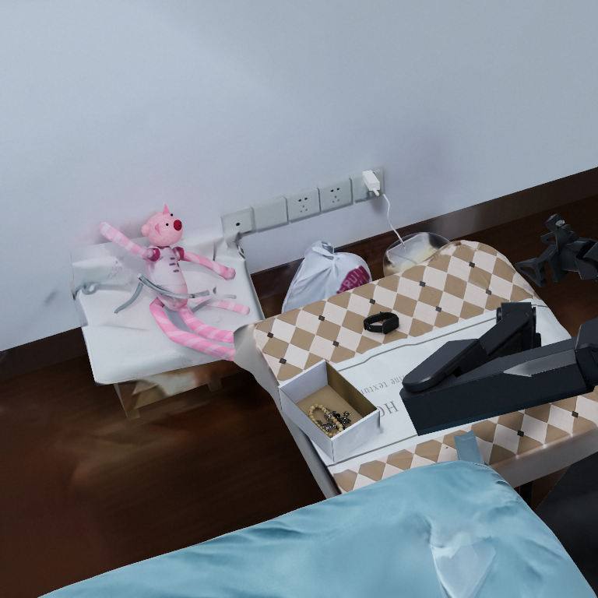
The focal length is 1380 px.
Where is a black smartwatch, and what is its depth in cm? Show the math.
Location: (392, 324)
Endpoints: (363, 320), (399, 324)
Size in pixels = √((399 − 363)² + (324 − 320)²) = 36 px
True size ≈ 7.7 cm
Distance from the camera = focal length × true size ÷ size in pixels = 1380 × 7.7 ÷ 36 = 295.2 cm
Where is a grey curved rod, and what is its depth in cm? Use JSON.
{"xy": [205, 293], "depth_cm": 334.7}
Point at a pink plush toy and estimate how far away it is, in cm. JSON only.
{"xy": [173, 280], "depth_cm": 338.6}
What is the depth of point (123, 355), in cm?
332.9
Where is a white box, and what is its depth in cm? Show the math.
Location: (318, 384)
Endpoints: (295, 375), (364, 443)
Size in pixels = √((364 − 295)² + (443 − 375)²) = 97 px
True size ≈ 19.9 cm
Distance from the camera = focal length × true size ÷ size in pixels = 1380 × 19.9 ÷ 97 = 283.1 cm
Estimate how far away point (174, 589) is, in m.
2.400
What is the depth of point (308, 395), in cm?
286.8
